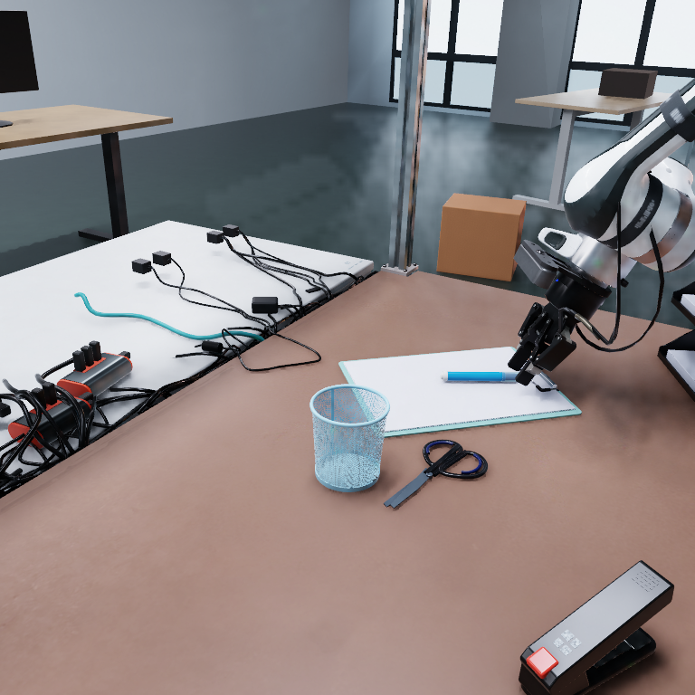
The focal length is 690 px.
How much more depth does the hub at pixel (94, 373) have than the light blue mesh cup at pixel (338, 476)?
Answer:
8.3 inches.
Camera distance of the black scissors at pixel (460, 454)?
Answer:
35.3 inches.
How far does point (535, 527) lie from the point of view of this shot?
Answer:
30.8 inches.
i need the depth for the stapler at pixel (618, 638)
Answer:
22.8 inches.
Along the viewing direction, how far away is the desk cables at pixel (271, 303)?
Answer:
51.6 inches.
Please report the distance between the lens and the blue marker at pixel (493, 375).
Answer:
42.0 inches.
Is point (281, 428) nearer to the point the photo was taken from than point (29, 324)? Return a boolean.
Answer:
True
